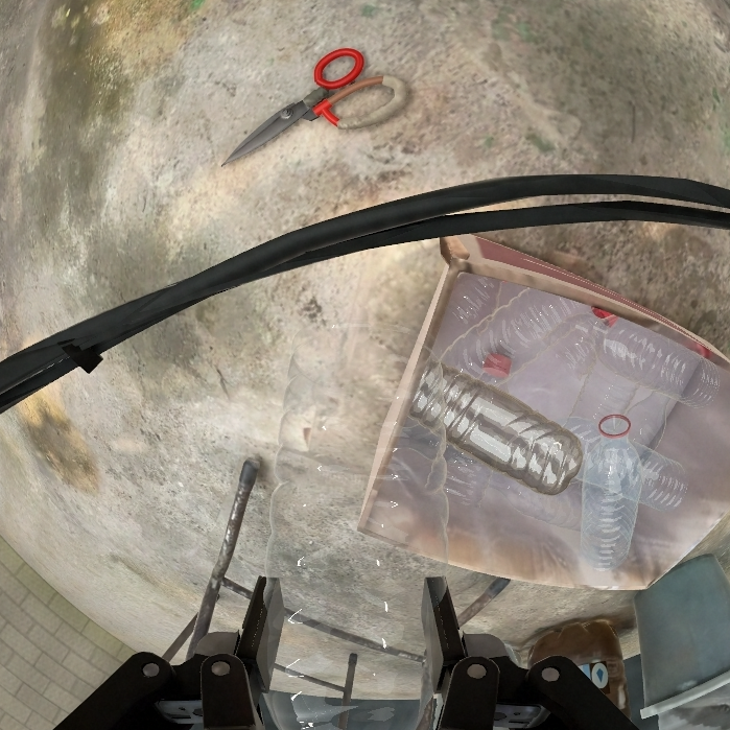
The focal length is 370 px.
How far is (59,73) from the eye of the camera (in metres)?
0.32

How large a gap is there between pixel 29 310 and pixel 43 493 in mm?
843

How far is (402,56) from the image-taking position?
27.5 centimetres

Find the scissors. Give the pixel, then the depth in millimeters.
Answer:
(285,119), 320 millimeters

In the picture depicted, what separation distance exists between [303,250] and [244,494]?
0.56 m

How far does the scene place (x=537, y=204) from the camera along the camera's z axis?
31.6 centimetres

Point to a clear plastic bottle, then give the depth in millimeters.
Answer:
[524, 436], 273 millimeters

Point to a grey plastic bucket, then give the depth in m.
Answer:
[669, 620], 0.436 m

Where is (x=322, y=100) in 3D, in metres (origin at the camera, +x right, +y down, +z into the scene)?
(-0.044, -0.272, 0.311)

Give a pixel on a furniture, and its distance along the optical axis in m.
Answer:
(203,619), 0.433 m

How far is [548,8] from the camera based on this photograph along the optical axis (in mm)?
214

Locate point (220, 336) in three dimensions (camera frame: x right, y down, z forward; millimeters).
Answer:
(-193, -37, 468)

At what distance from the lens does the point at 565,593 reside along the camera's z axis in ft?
1.96

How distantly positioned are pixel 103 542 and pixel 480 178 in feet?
4.75

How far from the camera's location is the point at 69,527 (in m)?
1.01

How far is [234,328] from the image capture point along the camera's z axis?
45.7cm

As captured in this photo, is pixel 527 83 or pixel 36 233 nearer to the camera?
pixel 527 83

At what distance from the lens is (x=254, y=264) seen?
0.05 meters

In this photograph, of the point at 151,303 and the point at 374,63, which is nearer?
the point at 151,303

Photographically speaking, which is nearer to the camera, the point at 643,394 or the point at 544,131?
the point at 544,131

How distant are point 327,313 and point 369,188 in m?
0.15
